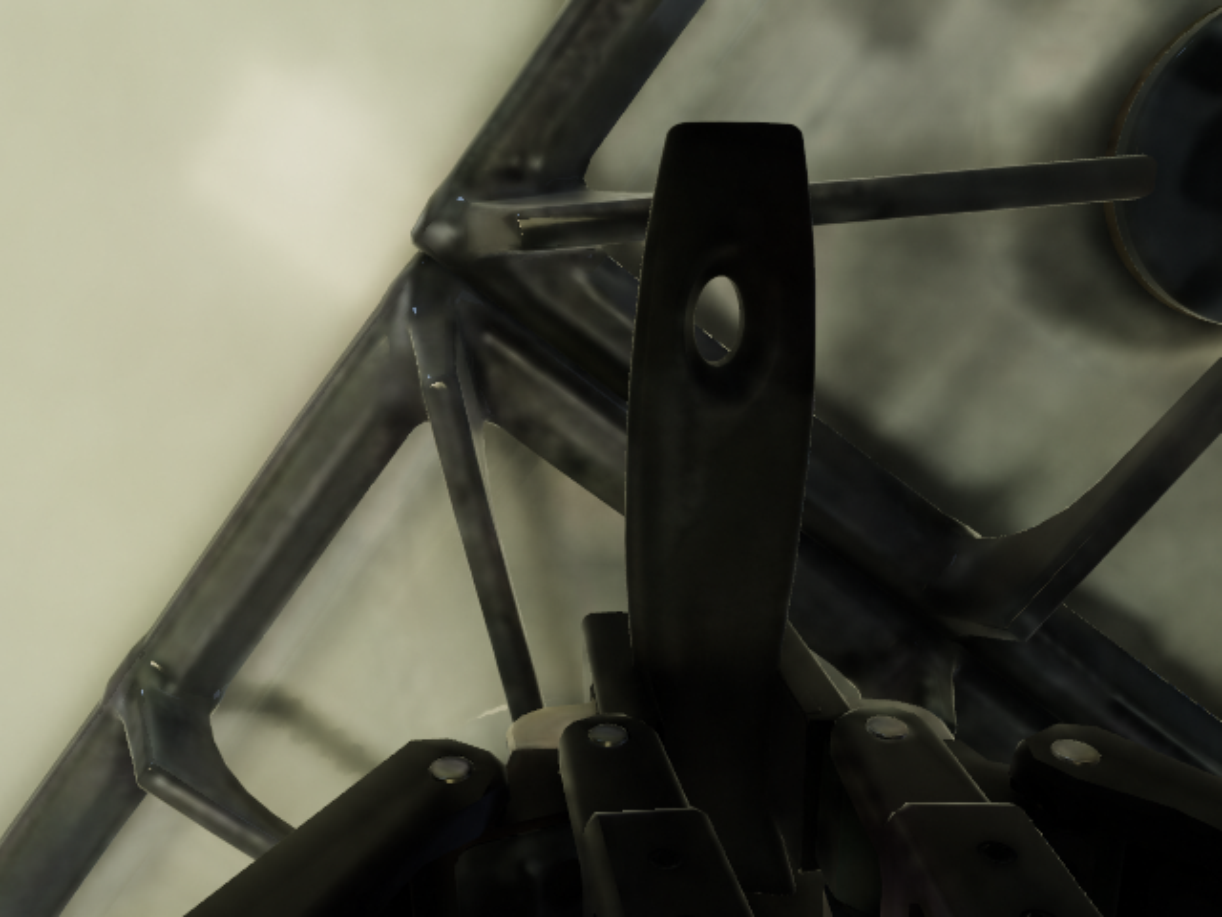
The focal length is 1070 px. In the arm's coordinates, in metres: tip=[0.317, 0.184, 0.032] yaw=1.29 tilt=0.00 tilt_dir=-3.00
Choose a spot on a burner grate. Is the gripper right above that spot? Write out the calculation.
Burner grate: at (1020, 595)
Where the gripper would land: (616, 510)
Gap right in the picture: about 0.068 m
Gap up in the picture: about 0.000 m
Picture right, in the arm's axes = (cos(yaw), sin(yaw)) = (cos(1.29), sin(1.29)) = (0.277, 0.961)
Picture up, in the arm's axes = (-sin(yaw), cos(yaw)) = (-0.961, 0.277)
Move = gap right * picture right + gap up * picture up = 0.068 * (0.277, 0.961) + 0.000 * (-0.961, 0.277) = (0.019, 0.065) m
Target = tip + move = (0.317, 0.184) + (0.019, 0.065) = (0.336, 0.249) m
Distance to move = sqrt(0.019^2 + 0.065^2) = 0.068 m
Lined up (within 0.02 m)? 0.068 >= 0.02, so no
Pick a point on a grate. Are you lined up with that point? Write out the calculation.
Grate: at (442, 323)
Where the gripper would land: (616, 510)
Gap right in the picture: about -0.037 m
Gap up in the picture: about 0.051 m
Picture right, in the arm's axes = (cos(yaw), sin(yaw)) = (cos(1.29), sin(1.29)) = (0.277, 0.961)
Picture up, in the arm's axes = (-sin(yaw), cos(yaw)) = (-0.961, 0.277)
Move = gap right * picture right + gap up * picture up = -0.037 * (0.277, 0.961) + 0.051 * (-0.961, 0.277) = (-0.059, -0.021) m
Target = tip + move = (0.317, 0.184) + (-0.059, -0.021) = (0.258, 0.163) m
Distance to move = sqrt((-0.059)^2 + (-0.021)^2) = 0.063 m
Lined up (within 0.02 m)? 0.063 >= 0.02, so no
